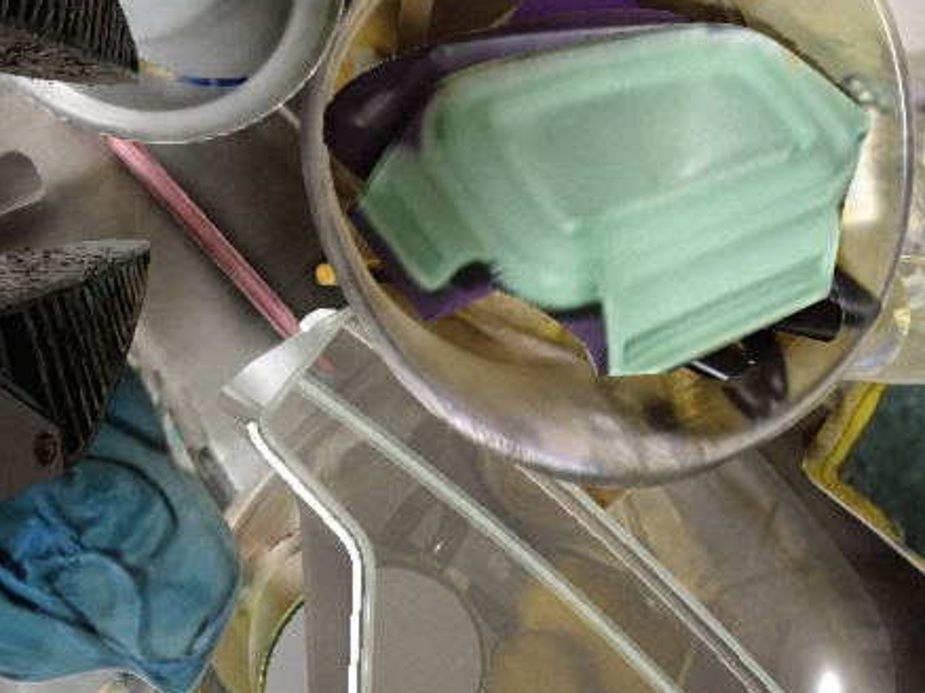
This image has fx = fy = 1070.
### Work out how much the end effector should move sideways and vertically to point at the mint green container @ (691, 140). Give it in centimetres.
11.0 to the right; 0.6 up

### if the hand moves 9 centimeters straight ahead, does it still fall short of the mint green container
Yes

